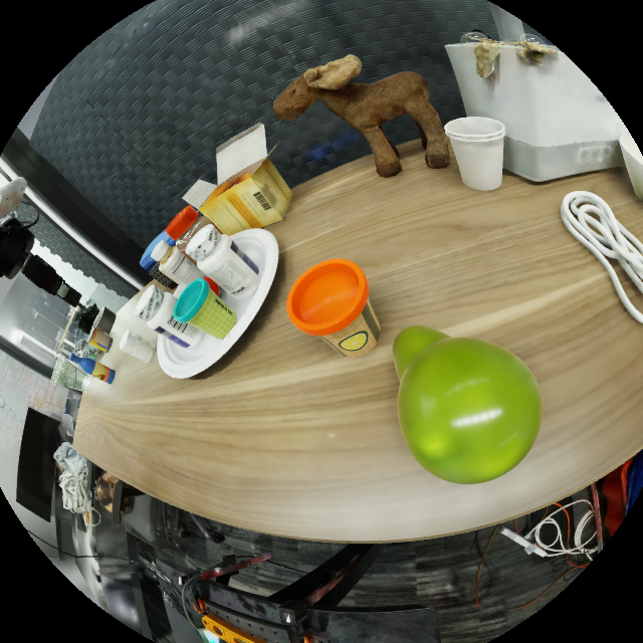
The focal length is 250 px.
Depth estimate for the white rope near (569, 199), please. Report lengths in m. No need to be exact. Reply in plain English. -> Approximately 0.12 m.
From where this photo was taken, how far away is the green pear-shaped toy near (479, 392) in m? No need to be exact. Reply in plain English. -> Estimated at 0.07 m.
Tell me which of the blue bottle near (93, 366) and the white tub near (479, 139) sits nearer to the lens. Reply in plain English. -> The white tub is closest.
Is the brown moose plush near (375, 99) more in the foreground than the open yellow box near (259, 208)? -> Yes.
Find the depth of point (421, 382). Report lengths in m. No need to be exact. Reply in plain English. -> It's roughly 0.09 m from the lens.
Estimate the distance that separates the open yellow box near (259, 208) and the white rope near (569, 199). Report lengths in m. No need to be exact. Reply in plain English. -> Straight line: 0.36 m.
